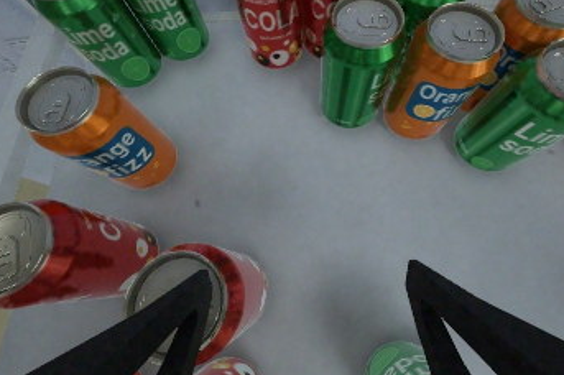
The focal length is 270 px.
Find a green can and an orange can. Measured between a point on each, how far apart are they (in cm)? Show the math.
Green can: pixel (508, 127), depth ≈ 21.1 cm
Orange can: pixel (117, 143), depth ≈ 20.5 cm
Offset across the image ≈ 30.3 cm
Depth offset = 21.1 - 20.5 = 0.6 cm
Straight-line distance = sqrt(offset across the image^2 + depth offset^2) = sqrt(30.3^2 + 0.6^2) = 30.3 cm
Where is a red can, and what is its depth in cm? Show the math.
Location: (99, 257)
Edges: (46, 199), (58, 303)
Size in the image = sqrt((58 - 46)^2 + (303 - 199)^2) = 105 px
True size ≈ 6.7 cm
Distance from the camera = focal length * true size / size in the image = 270 * 6.7 / 105 = 17.2 cm
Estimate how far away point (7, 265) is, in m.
0.152
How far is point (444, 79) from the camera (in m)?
0.198
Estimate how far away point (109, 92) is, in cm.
19.5
